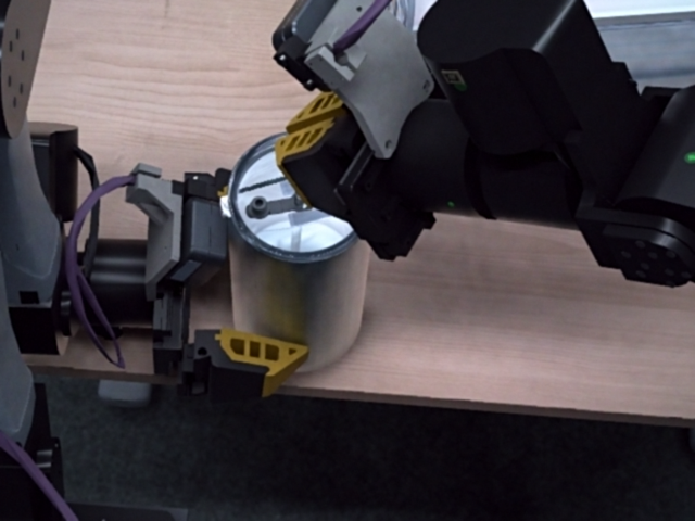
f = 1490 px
Checking the silver steel tumbler near (323, 289) against point (387, 55), the one with less depth is point (387, 55).
In camera coordinates, point (351, 179) has a depth of 71.9 cm.
Of point (234, 216) and point (536, 251), the more remote from the camera is point (536, 251).
